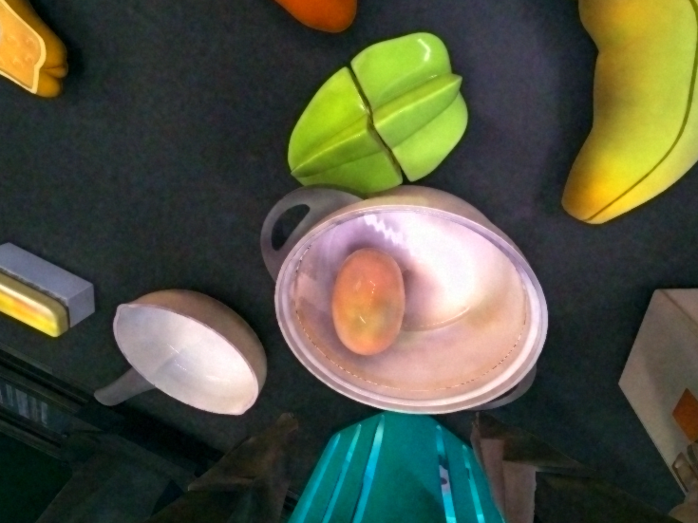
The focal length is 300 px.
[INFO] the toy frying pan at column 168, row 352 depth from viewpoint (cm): 26.7
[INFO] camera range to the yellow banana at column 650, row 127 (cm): 9.1
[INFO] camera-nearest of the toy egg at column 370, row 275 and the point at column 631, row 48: point at column 631, row 48
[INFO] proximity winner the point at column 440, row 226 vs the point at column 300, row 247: point at column 300, row 247
